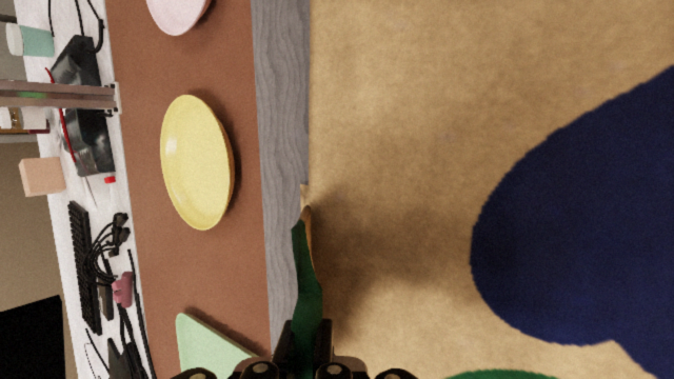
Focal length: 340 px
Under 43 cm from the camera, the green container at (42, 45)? No
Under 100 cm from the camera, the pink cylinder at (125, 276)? Yes
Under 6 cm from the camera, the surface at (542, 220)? No
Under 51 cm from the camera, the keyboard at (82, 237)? No
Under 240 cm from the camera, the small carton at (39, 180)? Yes
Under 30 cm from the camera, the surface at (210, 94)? No
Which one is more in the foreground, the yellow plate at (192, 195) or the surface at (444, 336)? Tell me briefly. The closer one is the surface at (444, 336).
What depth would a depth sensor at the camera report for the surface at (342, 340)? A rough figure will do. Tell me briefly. Depth: 20 cm.
